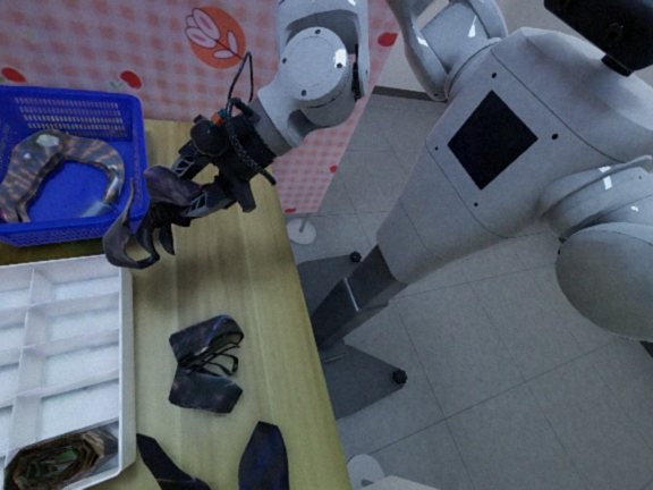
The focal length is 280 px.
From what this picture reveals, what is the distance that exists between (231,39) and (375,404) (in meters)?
1.420

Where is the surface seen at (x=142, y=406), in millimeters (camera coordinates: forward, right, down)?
(431, -294, 256)

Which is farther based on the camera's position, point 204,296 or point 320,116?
point 204,296

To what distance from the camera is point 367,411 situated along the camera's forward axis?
4.055ft

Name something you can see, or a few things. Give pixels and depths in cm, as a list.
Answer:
- dark tie (217, 389): 45.0 cm
- brown grey striped tie (31, 165): 53.5 cm
- blue plastic basket (79, 210): 55.5 cm

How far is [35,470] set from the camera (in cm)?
32.9

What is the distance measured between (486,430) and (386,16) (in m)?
1.711

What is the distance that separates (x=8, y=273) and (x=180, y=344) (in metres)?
0.280

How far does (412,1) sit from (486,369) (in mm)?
1694

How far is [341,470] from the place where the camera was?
1.556ft

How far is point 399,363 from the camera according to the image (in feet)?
4.590

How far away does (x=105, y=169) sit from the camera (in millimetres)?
611

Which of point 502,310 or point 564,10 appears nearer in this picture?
point 564,10

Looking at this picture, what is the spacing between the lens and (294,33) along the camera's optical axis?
1.083 ft

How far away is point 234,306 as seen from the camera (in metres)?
0.557

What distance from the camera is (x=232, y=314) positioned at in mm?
548

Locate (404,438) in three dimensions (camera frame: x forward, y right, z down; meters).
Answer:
(1.226, 0.329, 0.840)

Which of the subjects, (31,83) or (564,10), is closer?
(564,10)
